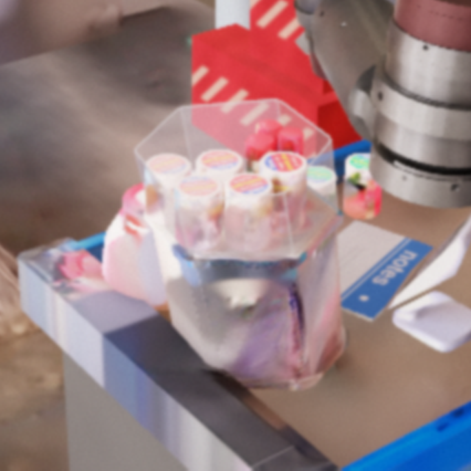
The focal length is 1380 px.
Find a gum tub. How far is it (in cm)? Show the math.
Position in the image: (256, 185)
Opposite edges: (224, 186), (271, 182)
Span in pixels = sqrt((271 - 224)**2 + (186 - 182)**2) = 47 px
True span ~ 5.0 cm
Depth = focal length * true span / span in pixels = 1380 * 5.0 / 47 = 146.8 cm
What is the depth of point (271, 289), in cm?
148.6
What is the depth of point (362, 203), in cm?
187.2
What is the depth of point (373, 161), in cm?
100.9
